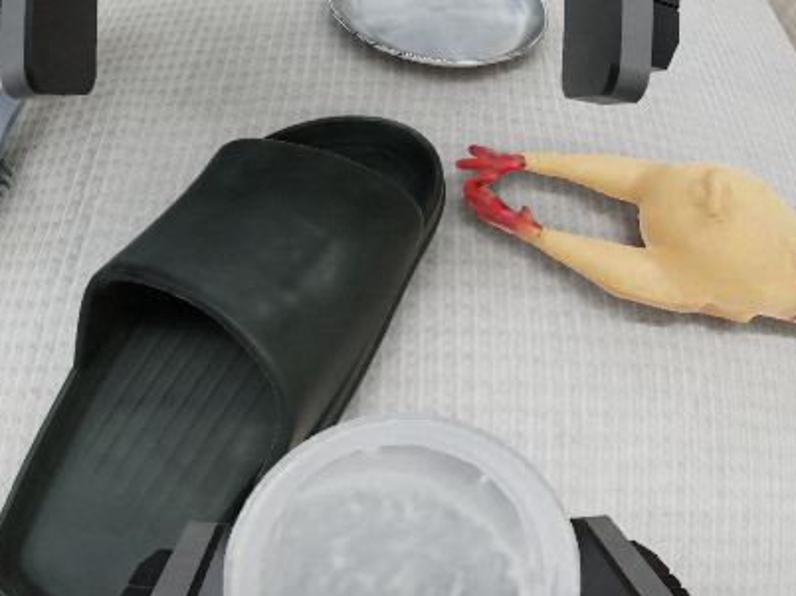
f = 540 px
In the gripper frame, what is the left/right and up/down move toward the yellow rubber chicken at 725,212? (in inches) Use a full sentence.
In the plane normal to the approach direction, the tool must move to align with the yellow rubber chicken at 725,212 by 6 inches right and 3 inches up.
